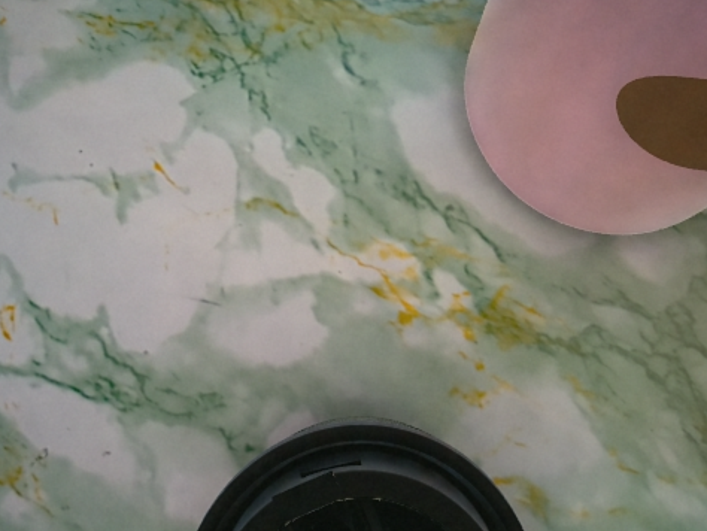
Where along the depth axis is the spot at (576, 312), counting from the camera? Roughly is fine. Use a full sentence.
The spot at (576, 312) is at a depth of 22cm.
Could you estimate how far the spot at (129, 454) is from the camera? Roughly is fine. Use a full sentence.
Measured from the camera, the spot at (129, 454) is 21cm away.
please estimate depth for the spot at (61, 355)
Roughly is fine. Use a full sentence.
The estimated depth of the spot at (61, 355) from the camera is 21cm.
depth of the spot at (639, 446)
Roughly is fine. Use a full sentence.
Measured from the camera, the spot at (639, 446) is 21cm away.
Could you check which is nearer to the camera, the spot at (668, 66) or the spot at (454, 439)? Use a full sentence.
Between the spot at (668, 66) and the spot at (454, 439), the one closer to the camera is the spot at (668, 66).
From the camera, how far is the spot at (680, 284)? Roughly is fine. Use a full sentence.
Seen from the camera, the spot at (680, 284) lies at a depth of 22cm.
